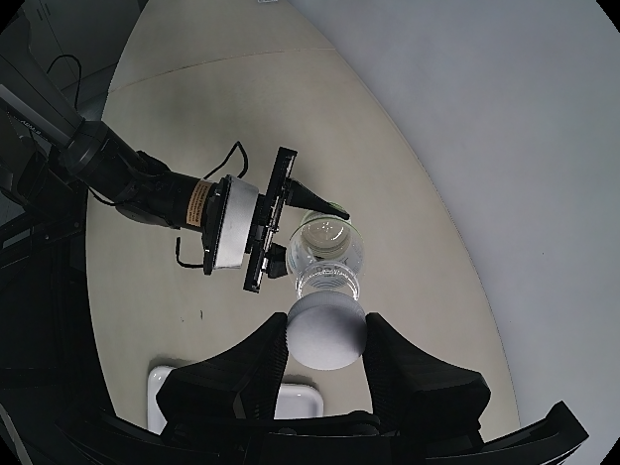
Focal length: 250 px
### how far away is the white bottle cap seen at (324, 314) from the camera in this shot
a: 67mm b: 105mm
b

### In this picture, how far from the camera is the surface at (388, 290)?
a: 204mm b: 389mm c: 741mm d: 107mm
b

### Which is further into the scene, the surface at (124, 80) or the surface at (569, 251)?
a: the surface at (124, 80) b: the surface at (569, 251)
a

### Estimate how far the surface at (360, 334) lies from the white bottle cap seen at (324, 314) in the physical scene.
20mm

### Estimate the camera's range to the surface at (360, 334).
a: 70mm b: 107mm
b

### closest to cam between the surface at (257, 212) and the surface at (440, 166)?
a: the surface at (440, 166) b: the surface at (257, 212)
b

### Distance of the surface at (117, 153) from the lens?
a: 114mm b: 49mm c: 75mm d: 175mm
d

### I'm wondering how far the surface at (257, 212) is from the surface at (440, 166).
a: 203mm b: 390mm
b

